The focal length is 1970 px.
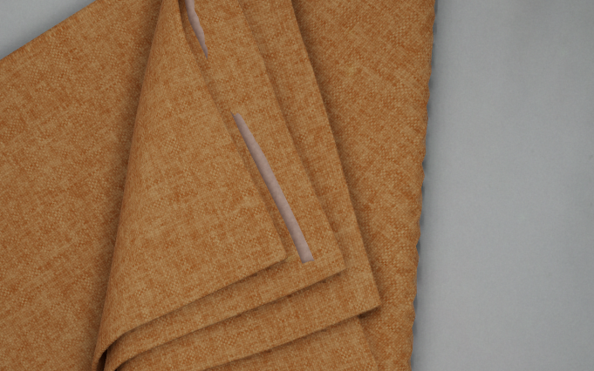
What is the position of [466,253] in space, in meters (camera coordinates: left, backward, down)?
(-0.085, -0.990, 0.035)

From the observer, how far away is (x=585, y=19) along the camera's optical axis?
1003 mm

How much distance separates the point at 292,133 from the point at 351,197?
43mm

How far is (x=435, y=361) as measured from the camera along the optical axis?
98.4 cm

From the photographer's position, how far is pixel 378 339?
3.149ft

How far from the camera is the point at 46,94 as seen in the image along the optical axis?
1002mm

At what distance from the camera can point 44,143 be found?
999 millimetres

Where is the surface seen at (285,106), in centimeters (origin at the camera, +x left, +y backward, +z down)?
(0.6, -97.5, -3.9)

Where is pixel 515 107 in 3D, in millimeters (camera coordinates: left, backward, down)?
(-111, -999, -40)

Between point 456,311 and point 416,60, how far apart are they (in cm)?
12.8

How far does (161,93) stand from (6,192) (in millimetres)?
99

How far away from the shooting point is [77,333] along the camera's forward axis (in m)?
0.985

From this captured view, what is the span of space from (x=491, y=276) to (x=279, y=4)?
0.173 meters

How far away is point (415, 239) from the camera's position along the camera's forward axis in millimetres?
974

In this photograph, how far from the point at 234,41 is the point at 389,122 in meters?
0.087

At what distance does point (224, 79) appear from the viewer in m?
0.972

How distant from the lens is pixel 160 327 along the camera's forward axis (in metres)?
0.958
